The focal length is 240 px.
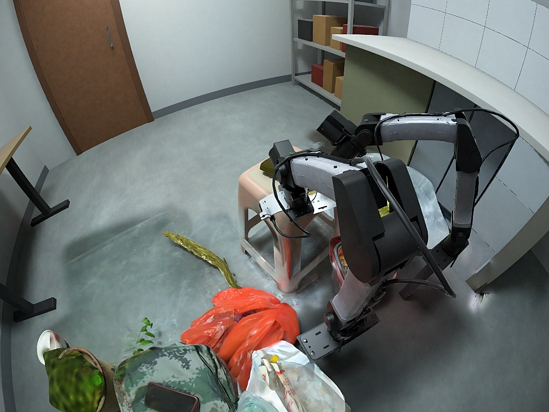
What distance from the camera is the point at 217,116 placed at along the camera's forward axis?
2109 millimetres

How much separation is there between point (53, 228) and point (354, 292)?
2106 mm

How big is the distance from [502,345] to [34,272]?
291.8 cm

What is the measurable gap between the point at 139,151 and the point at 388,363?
7.461ft

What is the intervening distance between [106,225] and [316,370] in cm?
148.0

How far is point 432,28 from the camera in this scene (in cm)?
110.8

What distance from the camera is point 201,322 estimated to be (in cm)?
80.2

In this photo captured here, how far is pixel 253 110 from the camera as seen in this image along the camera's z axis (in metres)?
2.141

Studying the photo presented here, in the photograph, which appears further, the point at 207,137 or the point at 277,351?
the point at 207,137

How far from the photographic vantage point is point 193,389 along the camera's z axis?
1.627 ft

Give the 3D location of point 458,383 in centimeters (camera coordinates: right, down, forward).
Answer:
(80.7, 77.9, 62.4)

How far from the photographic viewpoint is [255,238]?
3.978ft

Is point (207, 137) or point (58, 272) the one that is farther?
point (207, 137)

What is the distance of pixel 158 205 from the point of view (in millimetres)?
1403

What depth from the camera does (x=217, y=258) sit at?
1062mm

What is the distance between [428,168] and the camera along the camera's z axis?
1.134 m

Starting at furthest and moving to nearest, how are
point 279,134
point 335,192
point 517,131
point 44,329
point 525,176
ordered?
1. point 279,134
2. point 44,329
3. point 525,176
4. point 517,131
5. point 335,192

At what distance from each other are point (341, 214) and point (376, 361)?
2.880 ft

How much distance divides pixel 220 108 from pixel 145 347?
2133 millimetres

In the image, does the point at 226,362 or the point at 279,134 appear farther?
the point at 279,134

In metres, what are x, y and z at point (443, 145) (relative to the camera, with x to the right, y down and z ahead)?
(0.859, -0.307, 0.988)

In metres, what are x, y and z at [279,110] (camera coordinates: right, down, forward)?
(0.042, -0.880, 2.103)

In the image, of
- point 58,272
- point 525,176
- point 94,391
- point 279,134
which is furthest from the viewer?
point 279,134
